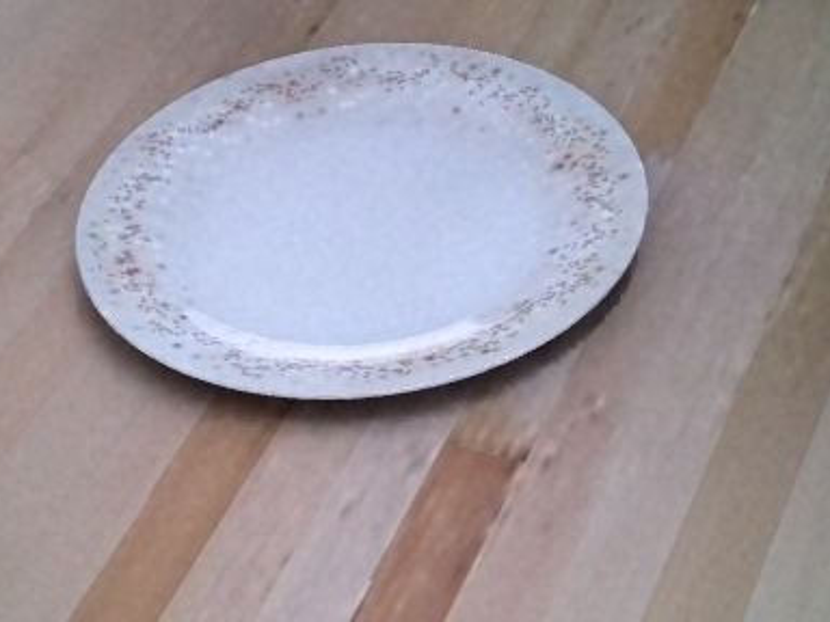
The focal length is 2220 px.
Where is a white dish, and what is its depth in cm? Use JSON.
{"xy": [450, 253], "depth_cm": 97.8}
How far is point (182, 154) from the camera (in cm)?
104.3
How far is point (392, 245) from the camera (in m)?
0.99
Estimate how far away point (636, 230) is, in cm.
95.2
